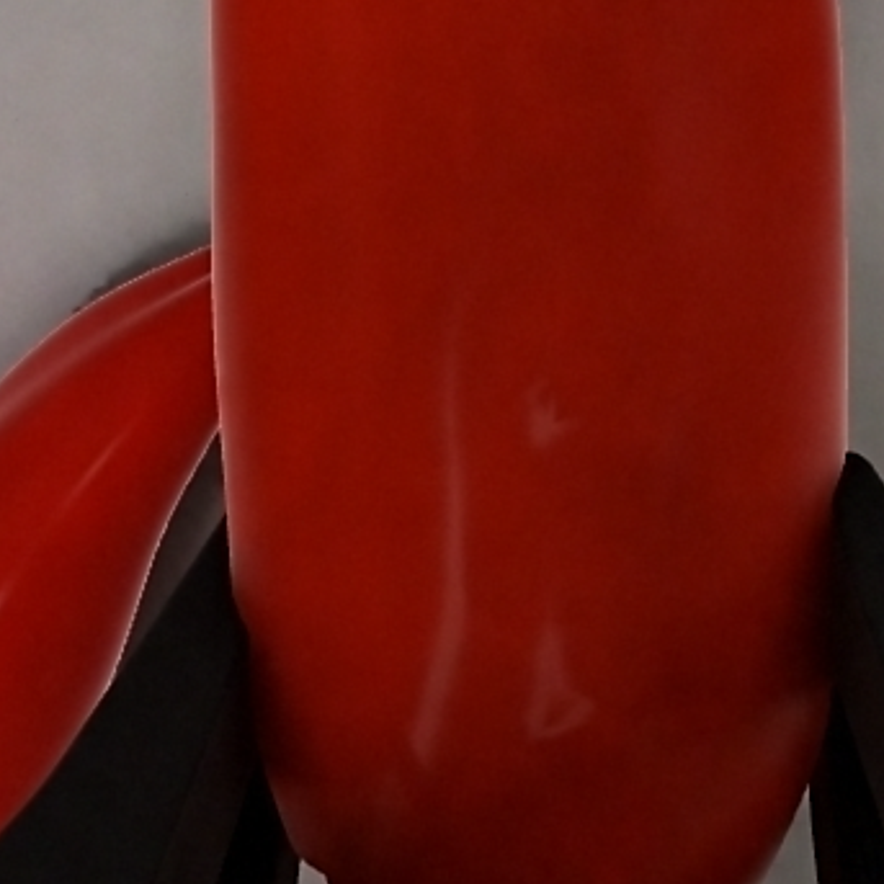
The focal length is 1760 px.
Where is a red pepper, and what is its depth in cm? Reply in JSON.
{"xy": [503, 527], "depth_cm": 9.5}
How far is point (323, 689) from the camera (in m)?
0.10
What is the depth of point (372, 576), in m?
0.10
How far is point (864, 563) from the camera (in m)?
0.10
